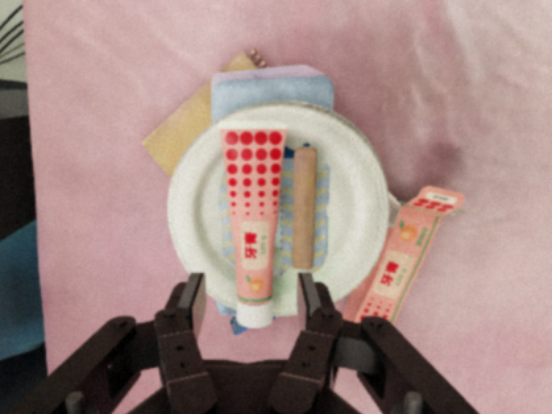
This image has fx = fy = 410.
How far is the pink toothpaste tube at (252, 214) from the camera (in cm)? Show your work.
Actual size ≈ 14.1 cm
Edges: (252, 121), (252, 304)
Size in pixels = 304 - 121 = 183 px
Distance from the camera = focal length · actual size / size in pixels = 410 · 14.1 / 183 = 31.6 cm
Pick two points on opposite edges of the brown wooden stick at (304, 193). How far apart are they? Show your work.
Actual size ≈ 10.4 cm
Edges: (303, 269), (305, 146)
Size in pixels = √((305 - 303)² + (269 - 146)²) = 123 px
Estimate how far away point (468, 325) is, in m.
0.49
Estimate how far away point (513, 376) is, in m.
0.51
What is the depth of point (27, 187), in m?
0.51
